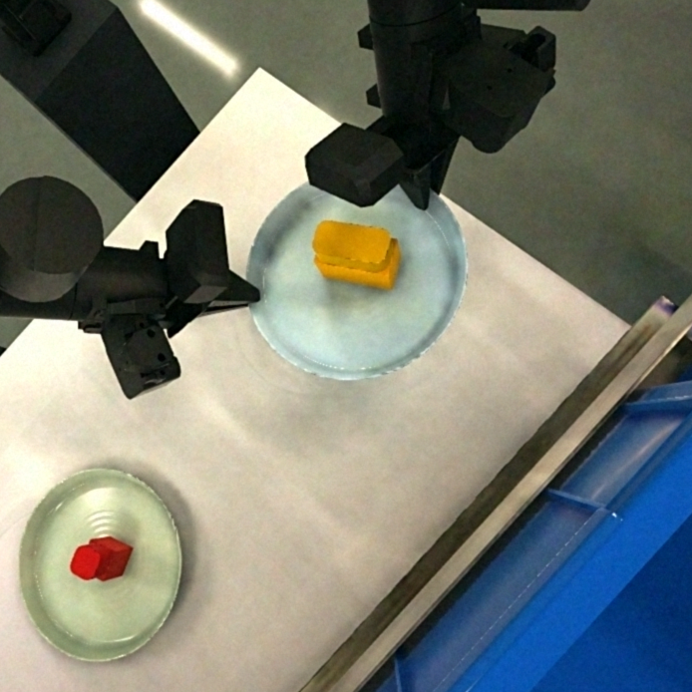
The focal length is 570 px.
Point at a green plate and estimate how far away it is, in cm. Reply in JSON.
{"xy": [64, 517], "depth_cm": 60.3}
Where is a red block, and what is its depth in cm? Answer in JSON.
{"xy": [99, 556], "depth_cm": 52.2}
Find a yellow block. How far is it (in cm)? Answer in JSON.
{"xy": [349, 249], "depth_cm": 43.2}
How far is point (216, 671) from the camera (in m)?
0.54
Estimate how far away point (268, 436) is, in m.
0.57
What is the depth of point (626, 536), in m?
0.22
